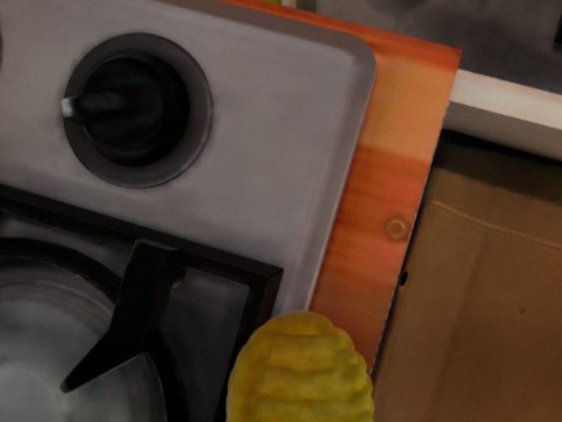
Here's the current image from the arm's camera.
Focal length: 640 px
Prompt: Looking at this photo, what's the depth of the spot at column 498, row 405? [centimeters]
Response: 28.7 cm

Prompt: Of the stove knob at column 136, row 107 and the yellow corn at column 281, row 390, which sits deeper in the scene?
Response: the stove knob

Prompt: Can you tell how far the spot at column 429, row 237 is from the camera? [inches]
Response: 11.2 in

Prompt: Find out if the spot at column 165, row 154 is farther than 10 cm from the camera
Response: yes

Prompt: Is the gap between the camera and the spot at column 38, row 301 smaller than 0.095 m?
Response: no

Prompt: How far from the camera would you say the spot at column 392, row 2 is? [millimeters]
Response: 762 mm

